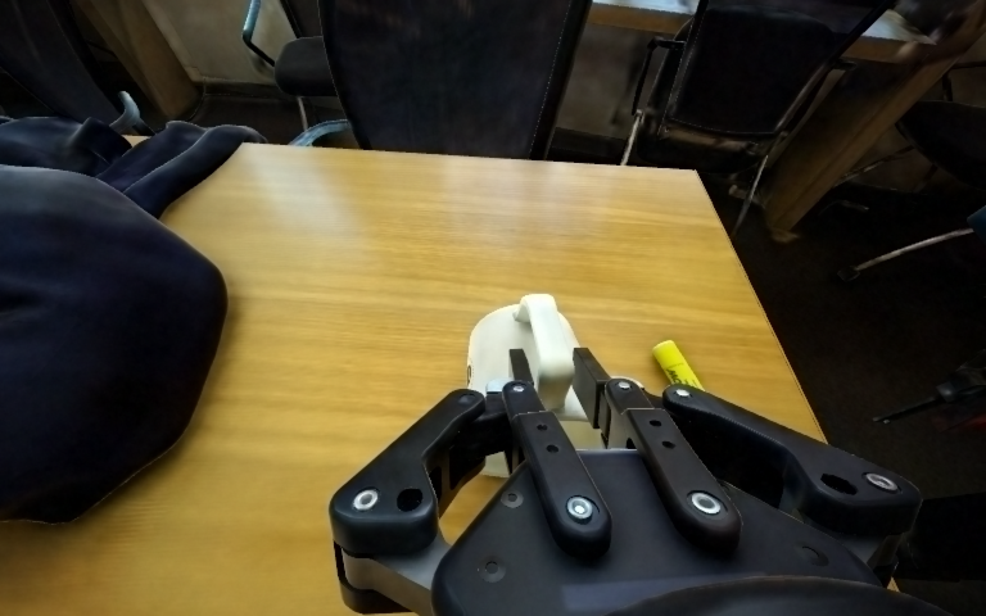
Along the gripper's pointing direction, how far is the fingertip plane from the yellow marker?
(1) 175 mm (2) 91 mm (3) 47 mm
(2)

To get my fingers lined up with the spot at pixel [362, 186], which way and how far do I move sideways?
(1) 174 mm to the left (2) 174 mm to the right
(1)

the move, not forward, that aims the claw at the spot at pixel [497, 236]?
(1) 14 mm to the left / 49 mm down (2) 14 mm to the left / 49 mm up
(2)

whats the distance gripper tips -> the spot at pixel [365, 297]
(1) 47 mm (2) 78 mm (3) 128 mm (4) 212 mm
(4)

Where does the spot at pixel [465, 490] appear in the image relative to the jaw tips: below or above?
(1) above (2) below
(2)

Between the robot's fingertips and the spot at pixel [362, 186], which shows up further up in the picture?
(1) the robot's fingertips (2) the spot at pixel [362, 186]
(2)

